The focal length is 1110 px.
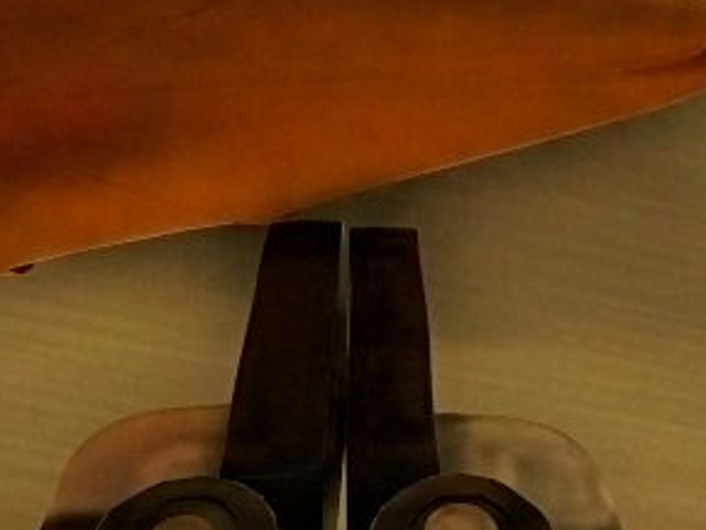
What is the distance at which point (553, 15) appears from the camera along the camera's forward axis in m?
0.088

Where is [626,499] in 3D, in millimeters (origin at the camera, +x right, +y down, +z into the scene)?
(33, 28, 136)

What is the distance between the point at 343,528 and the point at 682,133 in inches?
2.57

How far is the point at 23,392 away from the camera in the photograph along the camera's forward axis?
132mm

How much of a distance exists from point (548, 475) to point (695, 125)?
45 mm

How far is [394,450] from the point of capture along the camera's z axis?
78 mm

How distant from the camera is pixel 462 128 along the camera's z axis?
92mm

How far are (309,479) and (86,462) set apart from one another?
0.017m

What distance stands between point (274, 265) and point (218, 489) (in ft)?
0.103

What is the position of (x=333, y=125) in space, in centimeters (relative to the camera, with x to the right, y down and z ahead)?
(-0.2, -1.2, 9.1)

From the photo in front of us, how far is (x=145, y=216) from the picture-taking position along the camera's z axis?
3.86 inches

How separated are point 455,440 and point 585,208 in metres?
0.040

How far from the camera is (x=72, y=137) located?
0.302ft

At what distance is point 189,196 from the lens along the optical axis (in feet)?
0.316

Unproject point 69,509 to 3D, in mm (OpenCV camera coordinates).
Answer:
(-19, 17, 78)

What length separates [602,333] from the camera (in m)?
0.123

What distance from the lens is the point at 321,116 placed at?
9.1cm
